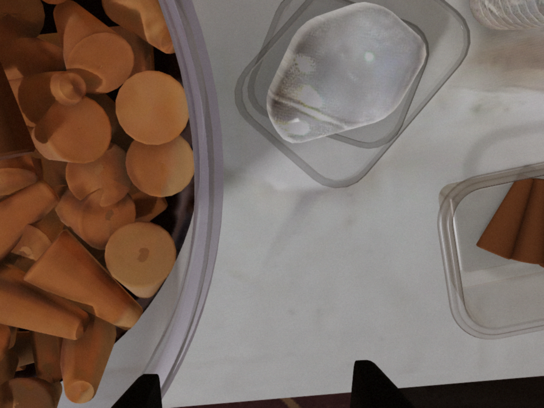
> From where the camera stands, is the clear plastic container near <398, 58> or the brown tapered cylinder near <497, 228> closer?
The clear plastic container.
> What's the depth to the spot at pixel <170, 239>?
158 millimetres.
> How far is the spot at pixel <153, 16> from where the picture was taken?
162 millimetres.
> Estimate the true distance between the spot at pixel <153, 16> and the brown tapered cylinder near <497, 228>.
202 millimetres.
